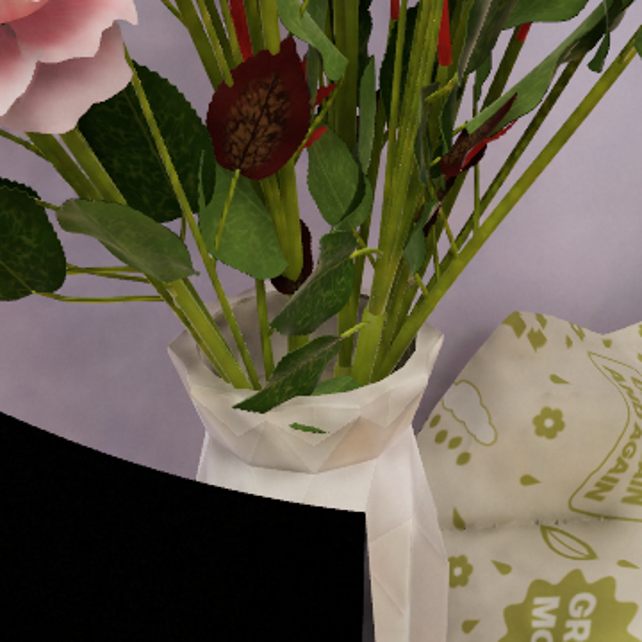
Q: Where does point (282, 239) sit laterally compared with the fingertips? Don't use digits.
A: six centimetres left
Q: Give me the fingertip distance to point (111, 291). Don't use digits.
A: thirty-one centimetres
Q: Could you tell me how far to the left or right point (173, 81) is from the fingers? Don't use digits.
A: eleven centimetres left
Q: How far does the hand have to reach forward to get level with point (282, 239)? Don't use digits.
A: sixteen centimetres
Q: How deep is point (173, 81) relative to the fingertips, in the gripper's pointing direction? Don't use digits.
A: twenty-seven centimetres
